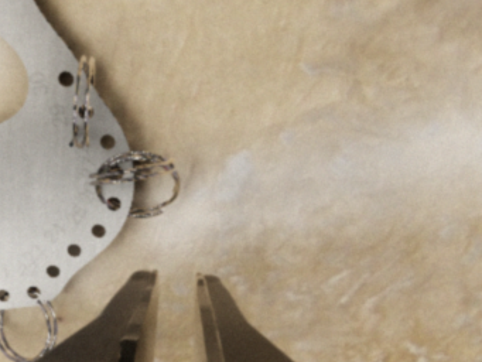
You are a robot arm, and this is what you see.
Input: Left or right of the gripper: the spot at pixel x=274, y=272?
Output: The spot at pixel x=274, y=272? right.
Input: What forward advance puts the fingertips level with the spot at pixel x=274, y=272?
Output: It's 20 millimeters.
